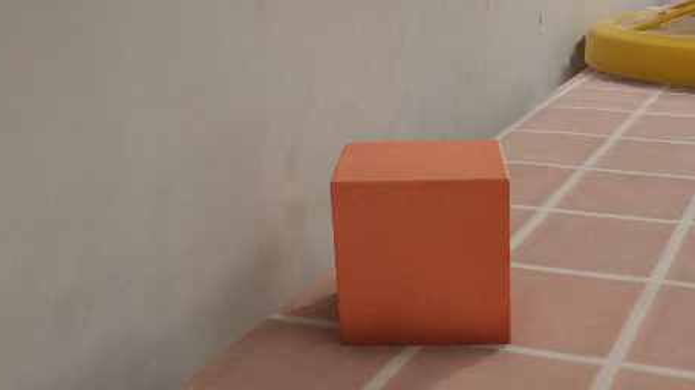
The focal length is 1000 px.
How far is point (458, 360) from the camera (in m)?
0.195
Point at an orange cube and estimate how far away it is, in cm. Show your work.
Location: (456, 253)
Endpoints: (333, 244), (509, 242)
Apparent span = sqrt((509 - 333)**2 + (244 - 242)**2) = 176 px
Real span ~ 3.4 cm
Depth = focal length * real span / apparent span = 1000 * 3.4 / 176 = 19.3 cm
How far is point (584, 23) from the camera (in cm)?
55.8
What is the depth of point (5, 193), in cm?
15.6
